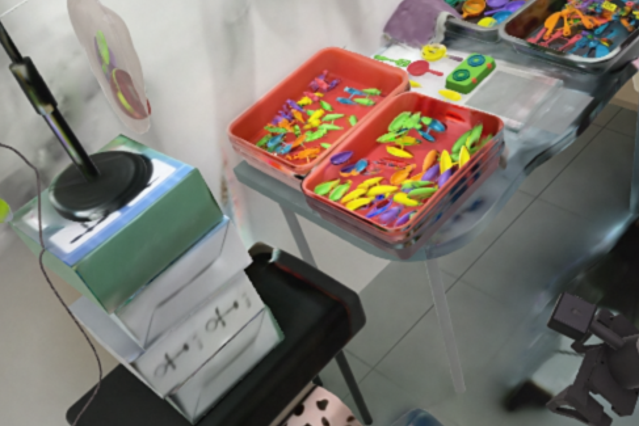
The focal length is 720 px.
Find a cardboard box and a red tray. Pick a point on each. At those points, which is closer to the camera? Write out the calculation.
Cardboard box: pixel (123, 254), depth ≈ 84.9 cm
Red tray: pixel (378, 71), depth ≈ 121.6 cm
Compare the depths: 84.9 < 121.6
Closer to the camera: cardboard box
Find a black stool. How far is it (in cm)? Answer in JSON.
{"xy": [319, 312], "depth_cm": 113.3}
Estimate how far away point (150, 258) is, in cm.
87.8
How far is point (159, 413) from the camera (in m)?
1.09
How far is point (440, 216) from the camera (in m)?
1.01
